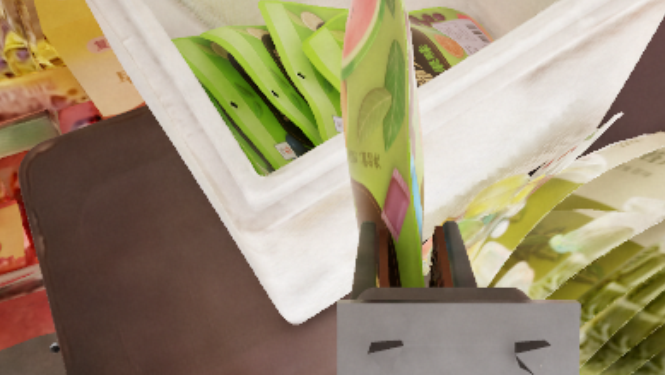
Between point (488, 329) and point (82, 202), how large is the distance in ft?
1.591

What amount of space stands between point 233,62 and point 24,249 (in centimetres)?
79.4

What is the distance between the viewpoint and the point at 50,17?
2.554 ft

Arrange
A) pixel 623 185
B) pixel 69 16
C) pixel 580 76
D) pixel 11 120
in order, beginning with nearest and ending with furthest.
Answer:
pixel 580 76 < pixel 623 185 < pixel 69 16 < pixel 11 120

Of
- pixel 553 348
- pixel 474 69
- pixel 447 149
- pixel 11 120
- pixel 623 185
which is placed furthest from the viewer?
pixel 11 120

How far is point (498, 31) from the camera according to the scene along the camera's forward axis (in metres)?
0.535

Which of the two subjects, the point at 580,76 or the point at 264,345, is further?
the point at 264,345

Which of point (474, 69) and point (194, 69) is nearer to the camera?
point (474, 69)

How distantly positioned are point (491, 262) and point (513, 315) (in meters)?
0.353

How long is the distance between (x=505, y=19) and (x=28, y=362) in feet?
2.177

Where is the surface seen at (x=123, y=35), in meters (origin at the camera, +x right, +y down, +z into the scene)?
(-0.105, -0.077, 0.363)

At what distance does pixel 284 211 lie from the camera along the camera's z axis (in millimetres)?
316

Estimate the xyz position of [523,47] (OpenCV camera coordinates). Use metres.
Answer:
(0.095, -0.070, 0.345)

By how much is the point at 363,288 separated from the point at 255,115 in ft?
0.871

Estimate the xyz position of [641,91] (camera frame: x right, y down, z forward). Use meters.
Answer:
(0.239, -0.074, 0.530)

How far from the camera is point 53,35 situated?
781mm

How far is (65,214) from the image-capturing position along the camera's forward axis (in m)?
0.516

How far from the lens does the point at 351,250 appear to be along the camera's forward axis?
40.0 centimetres

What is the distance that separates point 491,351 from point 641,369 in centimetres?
34.8

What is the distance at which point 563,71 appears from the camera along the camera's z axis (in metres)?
0.370

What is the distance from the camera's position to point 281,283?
380 mm

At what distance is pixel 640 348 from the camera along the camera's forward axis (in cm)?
37.5
